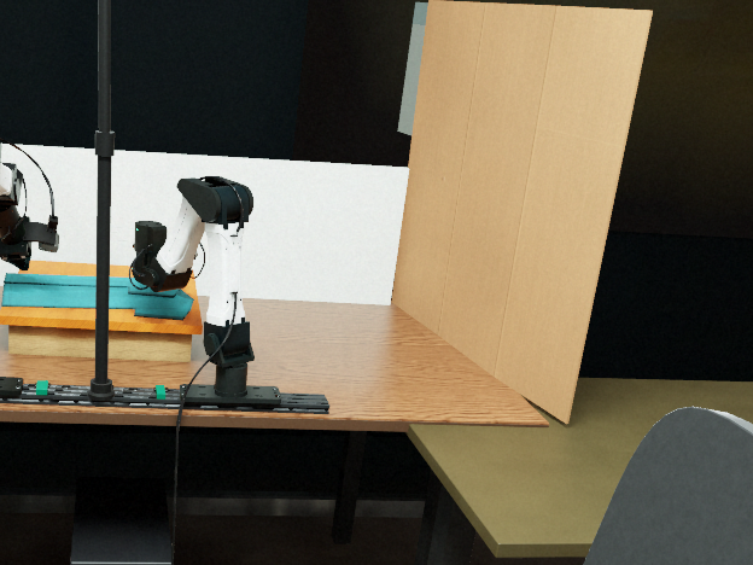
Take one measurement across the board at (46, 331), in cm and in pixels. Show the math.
Physical size ≈ 10.4 cm
Opposite edges: (45, 356), (47, 308)
Size in pixels = √((47 − 45)² + (356 − 308)²) = 48 px
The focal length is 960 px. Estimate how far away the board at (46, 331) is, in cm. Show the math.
Distance = focal length × physical size / size in pixels = 960 × 10.4 / 48 = 208.0 cm
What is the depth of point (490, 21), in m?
2.160
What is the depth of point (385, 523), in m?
3.048
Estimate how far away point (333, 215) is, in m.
2.588
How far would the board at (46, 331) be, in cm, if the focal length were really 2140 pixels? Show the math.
Distance = focal length × physical size / size in pixels = 2140 × 10.4 / 48 = 463.7 cm
